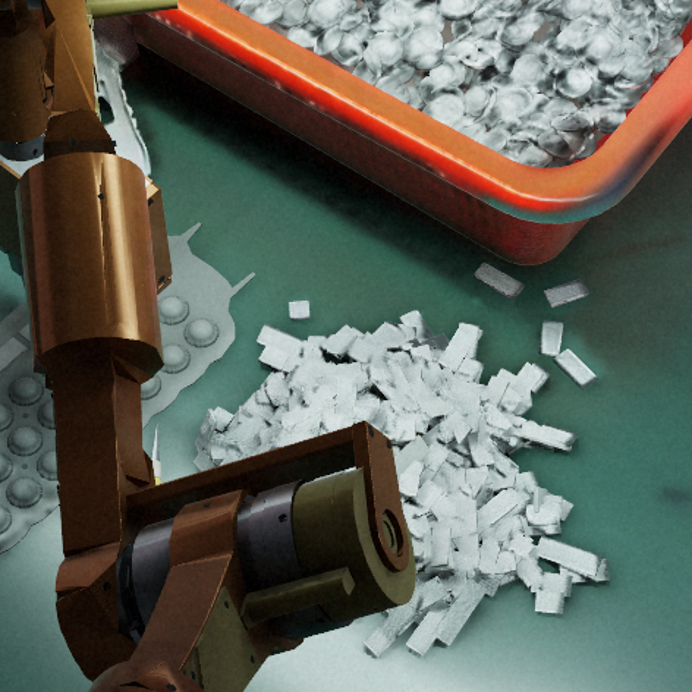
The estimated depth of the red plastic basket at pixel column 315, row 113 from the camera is 5.4 feet.
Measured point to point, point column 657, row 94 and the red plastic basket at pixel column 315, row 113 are 0.7 feet apart.
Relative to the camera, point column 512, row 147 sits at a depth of 5.1 feet.
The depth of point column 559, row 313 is 5.3 feet.
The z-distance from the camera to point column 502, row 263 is 5.4 feet.
